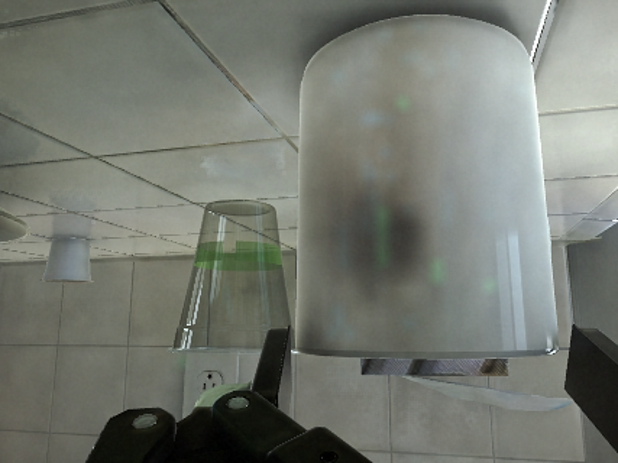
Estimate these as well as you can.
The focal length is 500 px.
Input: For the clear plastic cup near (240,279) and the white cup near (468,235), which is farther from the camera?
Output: It would be the clear plastic cup.
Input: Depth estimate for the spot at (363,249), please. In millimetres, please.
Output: I'd say 137 millimetres.
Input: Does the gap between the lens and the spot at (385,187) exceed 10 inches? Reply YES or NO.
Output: NO.
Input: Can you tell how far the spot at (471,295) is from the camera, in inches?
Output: I'd say 5.0 inches.
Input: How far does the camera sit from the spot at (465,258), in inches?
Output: Roughly 5.1 inches from the viewpoint.
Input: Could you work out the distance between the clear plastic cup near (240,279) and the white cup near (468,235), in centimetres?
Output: It's about 23.5 centimetres.
